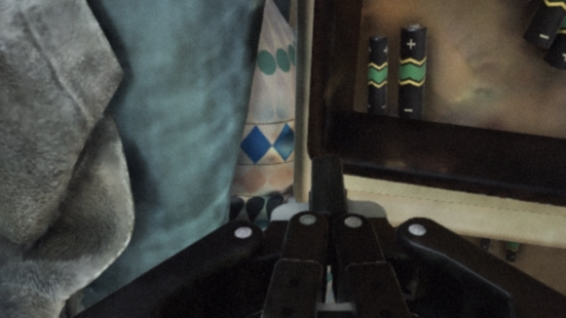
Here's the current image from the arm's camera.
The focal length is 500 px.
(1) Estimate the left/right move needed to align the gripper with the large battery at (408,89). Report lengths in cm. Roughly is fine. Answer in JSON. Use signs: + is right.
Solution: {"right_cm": 4}
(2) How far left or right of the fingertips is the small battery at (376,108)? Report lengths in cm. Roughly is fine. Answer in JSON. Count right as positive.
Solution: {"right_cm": 3}
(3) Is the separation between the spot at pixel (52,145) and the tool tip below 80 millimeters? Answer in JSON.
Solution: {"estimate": false}
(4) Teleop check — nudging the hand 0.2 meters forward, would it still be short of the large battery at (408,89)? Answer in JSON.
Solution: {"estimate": false}
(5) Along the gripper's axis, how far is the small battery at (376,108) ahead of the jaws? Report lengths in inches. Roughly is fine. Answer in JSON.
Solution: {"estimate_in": 3}
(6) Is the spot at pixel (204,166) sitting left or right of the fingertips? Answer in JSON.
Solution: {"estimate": "left"}
